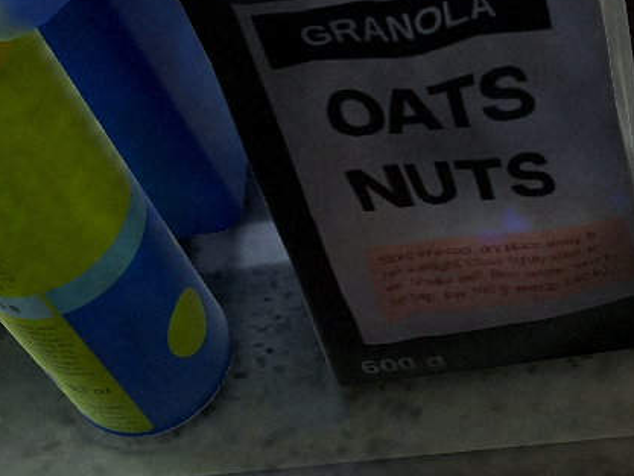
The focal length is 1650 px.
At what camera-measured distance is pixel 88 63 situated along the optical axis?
0.48 m

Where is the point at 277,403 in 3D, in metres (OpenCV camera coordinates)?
(-0.012, 0.052, 0.518)

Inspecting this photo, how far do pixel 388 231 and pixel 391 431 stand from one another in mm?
75

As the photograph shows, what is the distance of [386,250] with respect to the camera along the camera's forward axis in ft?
1.52

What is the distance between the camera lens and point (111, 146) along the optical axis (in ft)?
1.49

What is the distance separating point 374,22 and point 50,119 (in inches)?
3.34

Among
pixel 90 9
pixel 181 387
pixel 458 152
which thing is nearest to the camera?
pixel 458 152

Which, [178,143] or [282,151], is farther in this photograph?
[178,143]

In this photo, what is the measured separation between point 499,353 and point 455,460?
0.113 feet

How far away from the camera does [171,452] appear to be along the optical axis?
520mm

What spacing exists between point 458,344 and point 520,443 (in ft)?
0.11

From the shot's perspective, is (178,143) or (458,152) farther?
(178,143)

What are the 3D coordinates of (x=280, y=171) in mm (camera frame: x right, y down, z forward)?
(-10, -18, 441)

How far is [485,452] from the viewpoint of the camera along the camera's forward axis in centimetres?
49.2

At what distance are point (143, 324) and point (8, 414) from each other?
0.09 metres

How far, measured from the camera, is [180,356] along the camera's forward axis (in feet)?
1.64

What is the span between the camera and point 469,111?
1.379 feet

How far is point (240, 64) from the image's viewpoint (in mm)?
417

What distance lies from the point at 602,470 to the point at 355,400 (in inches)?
3.12

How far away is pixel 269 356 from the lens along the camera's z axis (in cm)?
52.8

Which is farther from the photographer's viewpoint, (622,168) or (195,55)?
(195,55)

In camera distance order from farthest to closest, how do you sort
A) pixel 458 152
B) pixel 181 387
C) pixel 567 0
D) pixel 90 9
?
pixel 181 387 > pixel 90 9 > pixel 458 152 > pixel 567 0

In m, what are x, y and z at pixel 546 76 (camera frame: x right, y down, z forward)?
(0.057, -0.040, 0.411)
